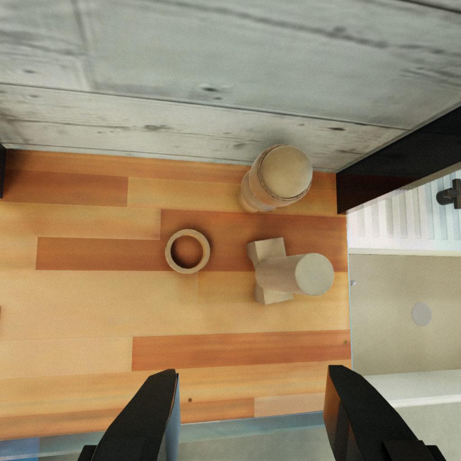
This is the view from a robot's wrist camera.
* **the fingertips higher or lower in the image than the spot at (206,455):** Higher
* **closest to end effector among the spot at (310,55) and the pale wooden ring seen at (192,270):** The spot at (310,55)
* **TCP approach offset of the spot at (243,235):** 23 centimeters
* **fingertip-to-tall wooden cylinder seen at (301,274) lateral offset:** Right 4 centimeters
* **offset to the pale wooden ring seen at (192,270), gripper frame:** Left 4 centimeters; down 4 centimeters; forward 19 centimeters
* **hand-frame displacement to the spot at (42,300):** Left 17 centimeters; down 5 centimeters; forward 17 centimeters
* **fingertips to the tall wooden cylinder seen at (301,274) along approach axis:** 11 centimeters
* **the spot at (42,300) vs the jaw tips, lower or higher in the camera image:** Higher
